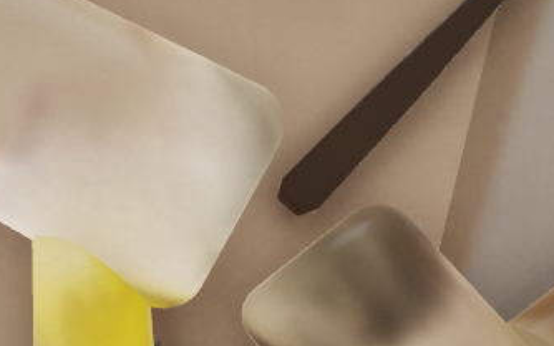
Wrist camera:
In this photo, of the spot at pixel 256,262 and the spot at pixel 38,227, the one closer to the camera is the spot at pixel 38,227.
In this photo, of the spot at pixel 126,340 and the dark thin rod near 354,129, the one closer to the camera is the spot at pixel 126,340.
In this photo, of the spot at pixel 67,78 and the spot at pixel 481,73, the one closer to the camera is the spot at pixel 67,78.
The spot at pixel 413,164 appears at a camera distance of 0.151 m.
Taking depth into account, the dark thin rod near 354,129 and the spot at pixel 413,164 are 0.018 m apart.
